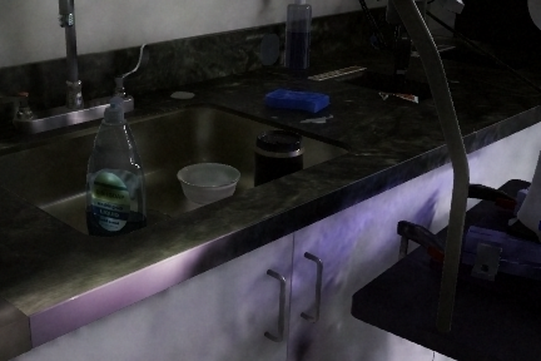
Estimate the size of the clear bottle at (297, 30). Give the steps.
Real span ≈ 15.1 cm
Edge pixels: (295, 69), (299, 5)
Span in pixels = √((299 − 295)² + (69 − 5)²) = 64 px
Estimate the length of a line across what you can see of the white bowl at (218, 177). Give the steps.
Real span ≈ 11.5 cm
Edge pixels: (182, 190), (237, 170)
Span in pixels = √((237 − 182)² + (190 − 170)²) = 59 px
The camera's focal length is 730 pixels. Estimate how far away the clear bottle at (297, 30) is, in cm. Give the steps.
Depth = focal length × real span / span in pixels = 730 × 15.1 / 64 = 172.2 cm
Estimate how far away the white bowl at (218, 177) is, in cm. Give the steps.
Depth = focal length × real span / span in pixels = 730 × 11.5 / 59 = 142.3 cm
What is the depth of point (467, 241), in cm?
104.9
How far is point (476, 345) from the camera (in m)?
0.895
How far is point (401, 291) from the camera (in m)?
1.013
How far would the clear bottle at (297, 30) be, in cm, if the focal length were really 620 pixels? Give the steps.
Depth = focal length × real span / span in pixels = 620 × 15.1 / 64 = 146.3 cm
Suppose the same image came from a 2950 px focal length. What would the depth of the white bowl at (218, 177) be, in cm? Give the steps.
Depth = focal length × real span / span in pixels = 2950 × 11.5 / 59 = 575.0 cm
